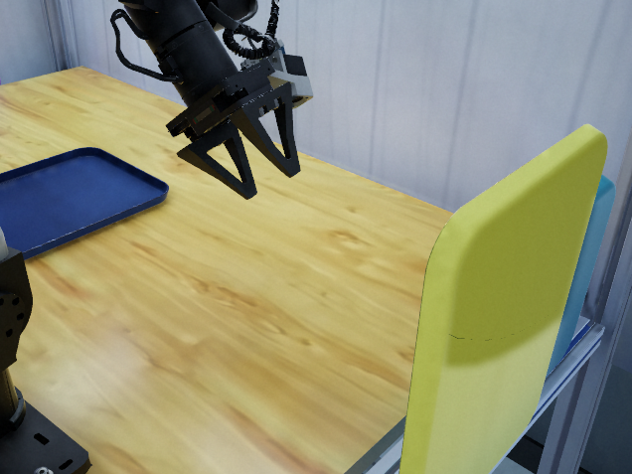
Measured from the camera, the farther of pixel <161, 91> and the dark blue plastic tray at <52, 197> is pixel <161, 91>.
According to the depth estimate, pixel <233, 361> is 0.618 m from the camera.
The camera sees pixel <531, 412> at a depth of 0.591 m.
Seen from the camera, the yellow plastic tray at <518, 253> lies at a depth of 0.403 m.
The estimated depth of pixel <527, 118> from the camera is 0.751 m.
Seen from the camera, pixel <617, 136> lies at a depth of 0.689 m.
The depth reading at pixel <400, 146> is 0.889 m.
